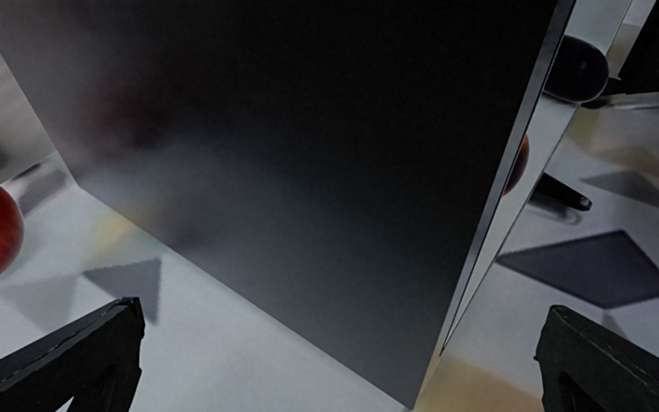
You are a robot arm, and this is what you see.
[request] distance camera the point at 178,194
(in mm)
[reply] That's 246 millimeters.
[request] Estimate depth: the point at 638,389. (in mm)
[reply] 63 millimeters, roughly.
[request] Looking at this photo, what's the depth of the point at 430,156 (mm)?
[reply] 122 millimeters from the camera.
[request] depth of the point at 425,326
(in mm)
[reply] 177 millimeters from the camera.
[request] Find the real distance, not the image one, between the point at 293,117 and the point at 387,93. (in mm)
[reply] Estimated: 40 millimeters.
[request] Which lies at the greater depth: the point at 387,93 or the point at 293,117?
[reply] The point at 293,117 is farther.
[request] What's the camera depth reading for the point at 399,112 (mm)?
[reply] I'd estimate 119 millimeters.
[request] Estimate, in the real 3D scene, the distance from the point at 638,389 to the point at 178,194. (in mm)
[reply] Approximately 227 millimeters.
